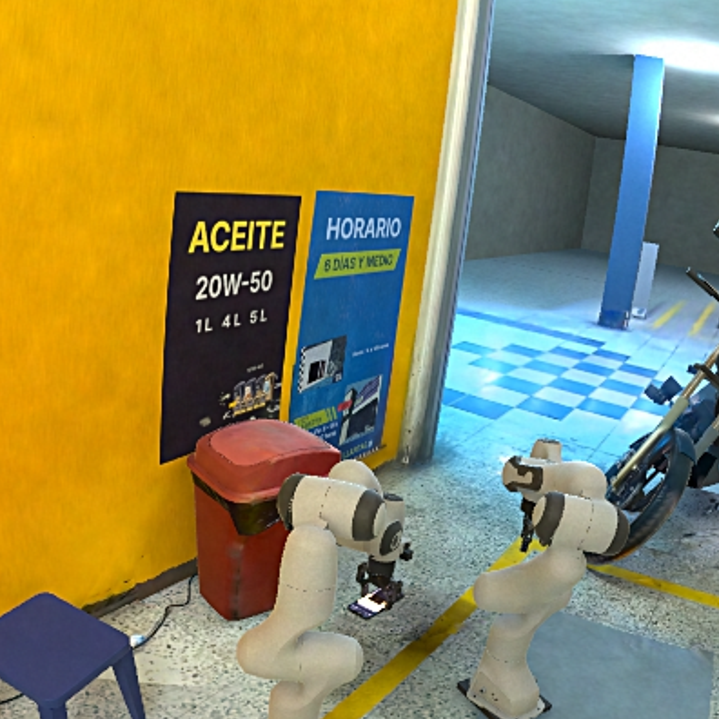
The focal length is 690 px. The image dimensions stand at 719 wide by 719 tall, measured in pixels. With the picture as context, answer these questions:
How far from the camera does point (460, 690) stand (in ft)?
5.650

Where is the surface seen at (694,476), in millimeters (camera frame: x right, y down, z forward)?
(1418, 526, 2674)

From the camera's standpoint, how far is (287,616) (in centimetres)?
125.6

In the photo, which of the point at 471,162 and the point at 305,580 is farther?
the point at 471,162

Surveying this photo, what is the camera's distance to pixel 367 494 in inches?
51.17

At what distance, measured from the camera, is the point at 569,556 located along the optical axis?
1.383 metres

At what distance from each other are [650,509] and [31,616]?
1.872 m

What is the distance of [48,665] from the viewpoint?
1234mm

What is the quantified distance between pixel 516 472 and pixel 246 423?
780 millimetres

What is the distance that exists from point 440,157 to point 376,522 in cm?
189.1

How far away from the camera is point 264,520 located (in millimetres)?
1782

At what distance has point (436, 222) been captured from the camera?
2819 millimetres

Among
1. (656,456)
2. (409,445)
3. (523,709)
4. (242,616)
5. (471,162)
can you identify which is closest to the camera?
(523,709)

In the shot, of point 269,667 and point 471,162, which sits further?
point 471,162

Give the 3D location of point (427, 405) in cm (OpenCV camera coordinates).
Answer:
(30.9, 21.2, 312.2)

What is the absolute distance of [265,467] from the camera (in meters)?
1.779

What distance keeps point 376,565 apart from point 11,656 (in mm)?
939
